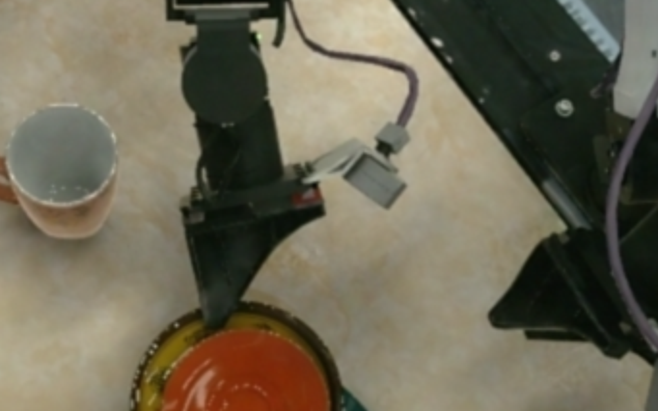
1. The orange red bowl at (x=261, y=390) — depth, in metres? Just the number.
1.17
2. Could you work out the distance between the orange red bowl at (x=261, y=390) and the spot at pixel (x=572, y=155), in metres? Just the number.
0.33
3. The spot at pixel (x=350, y=66) — depth, in metres? Just the number.
1.36
4. distance from the spot at pixel (x=159, y=408) to the spot at pixel (x=539, y=222), in metres? Just the number.
0.35
5. how far between the spot at pixel (x=471, y=151) and the spot at pixel (x=350, y=66)
(in metres) Just the number.
0.12
